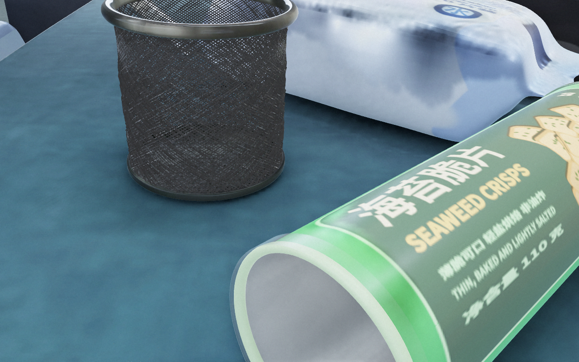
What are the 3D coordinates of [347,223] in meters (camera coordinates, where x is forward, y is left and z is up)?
(0.141, -0.015, -0.011)

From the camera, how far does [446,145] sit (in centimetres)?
33.3

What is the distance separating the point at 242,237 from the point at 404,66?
5.80 inches

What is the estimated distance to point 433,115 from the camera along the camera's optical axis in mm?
317

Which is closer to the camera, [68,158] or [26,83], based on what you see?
[68,158]

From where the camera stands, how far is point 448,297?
0.129m

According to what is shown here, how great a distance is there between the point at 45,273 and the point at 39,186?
0.235ft

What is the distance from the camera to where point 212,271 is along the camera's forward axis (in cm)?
21.9

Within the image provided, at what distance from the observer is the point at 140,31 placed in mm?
222

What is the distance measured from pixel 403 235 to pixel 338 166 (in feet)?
0.548

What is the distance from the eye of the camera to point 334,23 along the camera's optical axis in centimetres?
33.1

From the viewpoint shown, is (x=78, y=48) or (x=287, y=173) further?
(x=78, y=48)

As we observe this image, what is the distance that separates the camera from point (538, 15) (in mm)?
383

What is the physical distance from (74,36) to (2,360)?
0.391 metres

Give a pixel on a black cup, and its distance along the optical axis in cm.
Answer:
(199,175), 25.7 cm

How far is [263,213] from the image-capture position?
258 millimetres

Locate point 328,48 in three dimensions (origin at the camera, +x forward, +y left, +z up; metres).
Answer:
(0.339, -0.025, 0.084)

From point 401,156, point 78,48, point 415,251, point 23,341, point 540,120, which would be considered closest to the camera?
point 415,251
